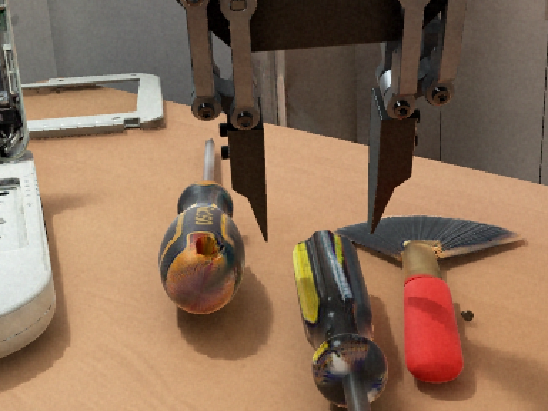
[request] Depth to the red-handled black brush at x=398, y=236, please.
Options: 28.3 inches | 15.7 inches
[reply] 15.7 inches
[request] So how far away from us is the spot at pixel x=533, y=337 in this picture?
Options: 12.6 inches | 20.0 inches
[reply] 12.6 inches
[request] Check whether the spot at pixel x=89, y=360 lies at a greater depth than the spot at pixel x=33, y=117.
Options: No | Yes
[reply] No
